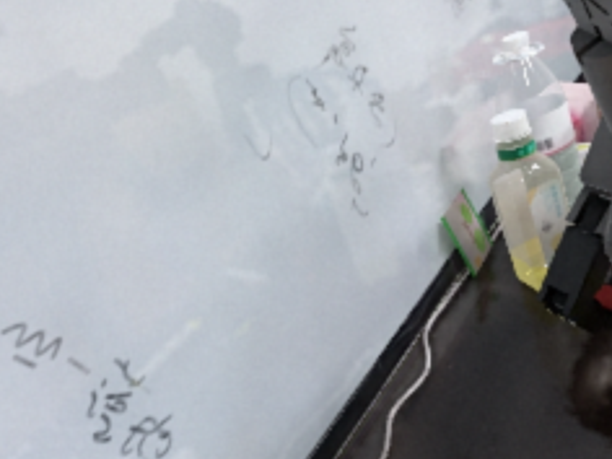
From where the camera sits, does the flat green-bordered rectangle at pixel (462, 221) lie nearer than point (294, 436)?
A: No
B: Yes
A
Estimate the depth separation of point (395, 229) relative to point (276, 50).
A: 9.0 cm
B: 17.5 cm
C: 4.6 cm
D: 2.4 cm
B
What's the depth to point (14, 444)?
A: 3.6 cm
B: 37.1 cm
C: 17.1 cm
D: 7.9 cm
B
